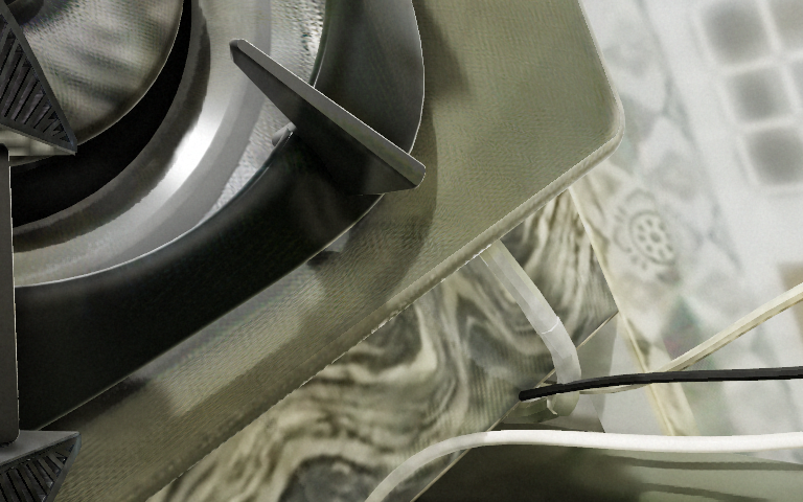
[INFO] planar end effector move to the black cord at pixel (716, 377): right 0.214 m / down 0.042 m
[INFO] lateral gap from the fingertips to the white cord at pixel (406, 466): right 0.067 m
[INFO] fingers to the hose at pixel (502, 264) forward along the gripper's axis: 0.279 m
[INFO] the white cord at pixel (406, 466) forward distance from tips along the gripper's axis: 0.219 m
